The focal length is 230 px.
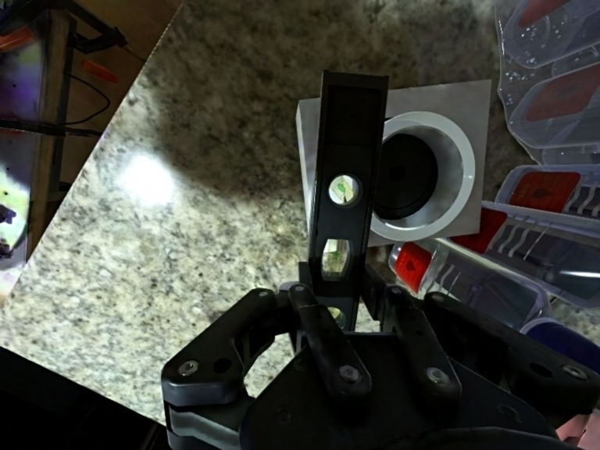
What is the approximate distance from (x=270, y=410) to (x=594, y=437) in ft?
1.107

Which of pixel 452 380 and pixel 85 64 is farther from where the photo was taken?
pixel 85 64

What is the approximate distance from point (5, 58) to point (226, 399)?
536 mm

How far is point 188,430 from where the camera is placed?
0.221ft

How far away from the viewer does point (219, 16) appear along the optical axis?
0.228 meters

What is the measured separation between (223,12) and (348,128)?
0.667 ft

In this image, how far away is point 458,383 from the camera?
64 mm

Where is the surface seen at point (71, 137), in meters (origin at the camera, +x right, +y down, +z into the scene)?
(-1.007, -0.387, 1.016)

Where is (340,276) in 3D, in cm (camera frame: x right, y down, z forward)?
(2.8, 3.7, 16.2)

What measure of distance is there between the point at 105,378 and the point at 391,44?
55.3 centimetres

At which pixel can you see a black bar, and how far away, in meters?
[348,101], 0.137 meters

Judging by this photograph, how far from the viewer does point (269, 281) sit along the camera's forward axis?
300 millimetres

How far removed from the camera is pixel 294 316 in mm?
116

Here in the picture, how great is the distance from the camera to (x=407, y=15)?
0.776 ft

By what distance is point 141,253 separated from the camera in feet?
0.926

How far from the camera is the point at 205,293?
299 millimetres

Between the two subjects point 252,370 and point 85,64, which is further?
point 85,64

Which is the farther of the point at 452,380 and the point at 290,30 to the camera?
the point at 290,30
